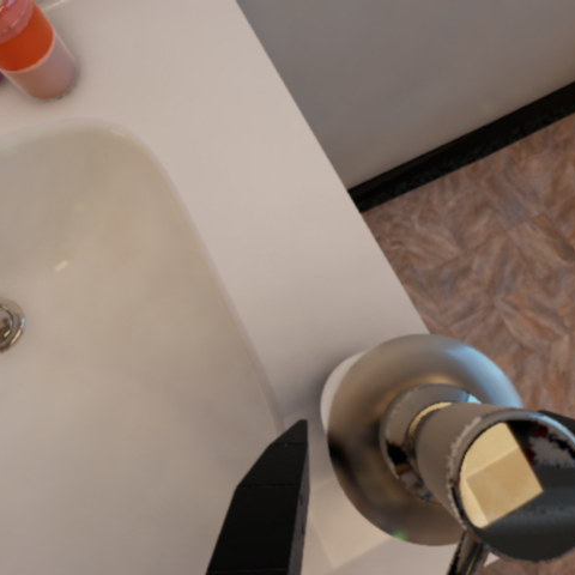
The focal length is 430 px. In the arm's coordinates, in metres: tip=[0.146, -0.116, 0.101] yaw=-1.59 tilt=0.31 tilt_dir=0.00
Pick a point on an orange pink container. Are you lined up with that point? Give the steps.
Orange pink container: pixel (38, 54)
Going straight down, the gripper lands at: (377, 409)
Offset right in the picture ~ -0.195 m
Offset up in the picture ~ 0.218 m
Picture right, in the arm's axes = (cos(yaw), sin(yaw)) = (cos(-1.59), sin(-1.59)) = (-0.019, -1.000)
Picture up, in the arm's axes = (-sin(yaw), cos(yaw)) = (1.000, -0.019)
Move = offset right * picture right + offset up * picture up = -0.195 * (-0.019, -1.000) + 0.218 * (1.000, -0.019) = (0.222, 0.191) m
New position = tip + move = (0.146, -0.116) + (0.222, 0.191) = (0.368, 0.075) m
Length of the move = sqrt(0.222**2 + 0.191**2) = 0.293 m
Lined up (within 0.02 m)? 0.293 >= 0.02, so no
